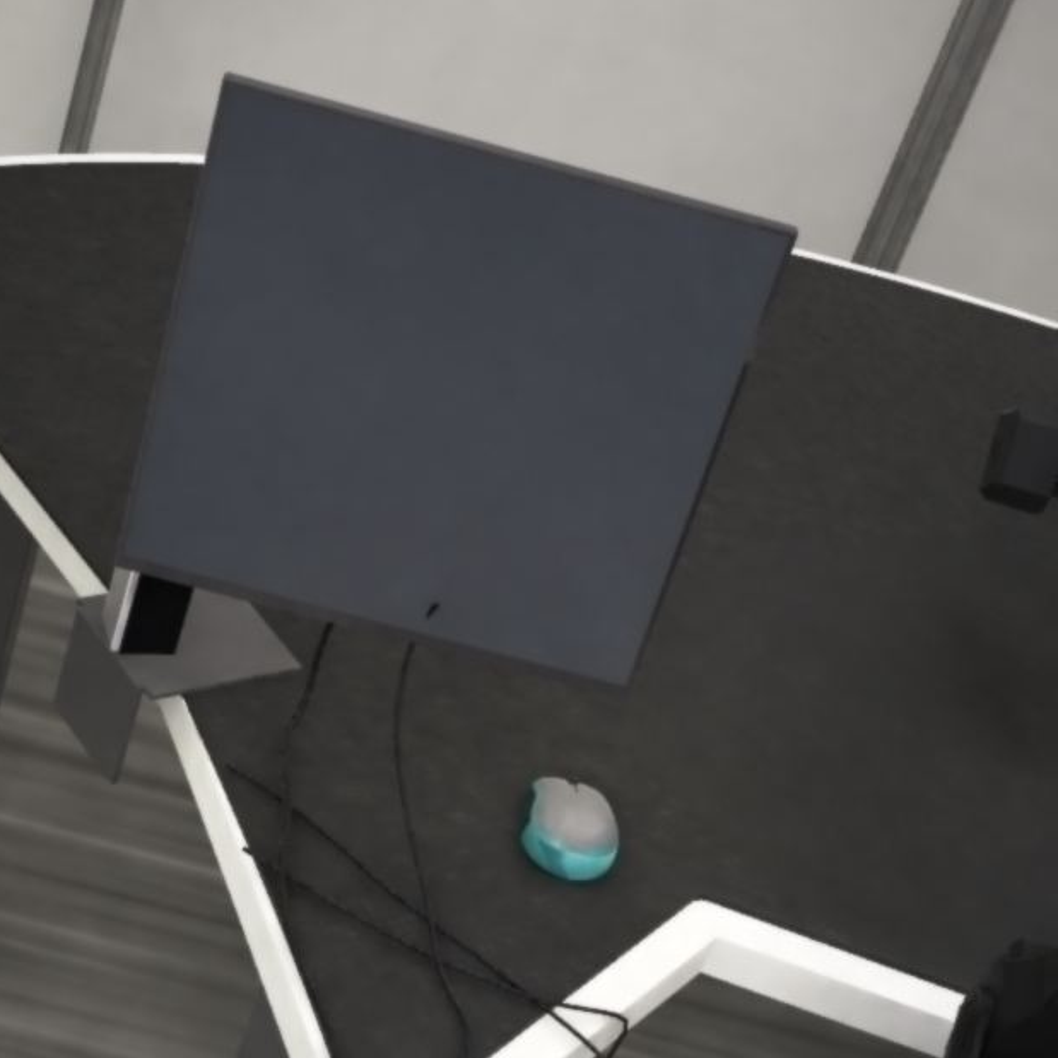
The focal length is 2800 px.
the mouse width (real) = 0.07m
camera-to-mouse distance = 1.87m
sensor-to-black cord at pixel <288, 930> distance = 1.76m
